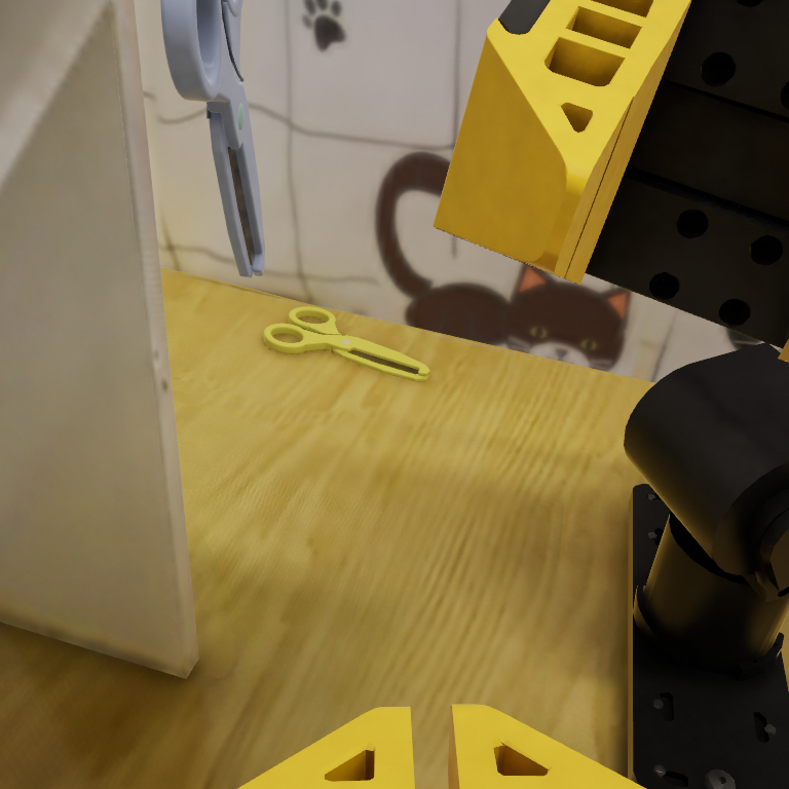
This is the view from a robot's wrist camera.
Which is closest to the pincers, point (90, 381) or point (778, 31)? point (778, 31)
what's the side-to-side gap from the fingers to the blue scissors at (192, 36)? left: 5.0 centimetres
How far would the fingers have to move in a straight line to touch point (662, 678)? 33.3 centimetres
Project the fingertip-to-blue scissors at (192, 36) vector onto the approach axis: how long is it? 14.9 centimetres
